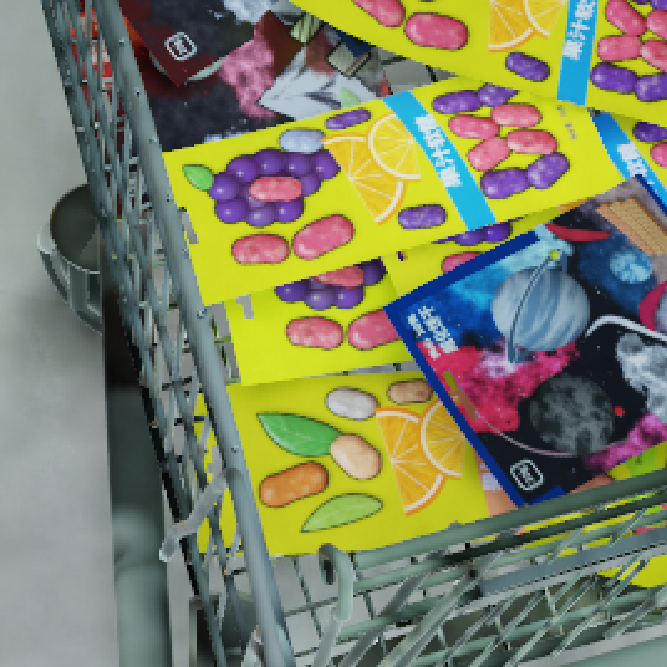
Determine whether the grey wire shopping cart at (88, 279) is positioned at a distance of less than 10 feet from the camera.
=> yes
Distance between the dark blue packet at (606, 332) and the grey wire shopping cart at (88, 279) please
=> 1.9 feet
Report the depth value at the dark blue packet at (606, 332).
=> 6.6 feet
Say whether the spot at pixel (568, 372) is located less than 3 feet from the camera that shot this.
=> no
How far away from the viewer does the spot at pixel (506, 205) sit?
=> 6.7 feet
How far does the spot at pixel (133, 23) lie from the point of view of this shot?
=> 6.8 feet
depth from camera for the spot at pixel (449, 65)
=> 6.8 feet
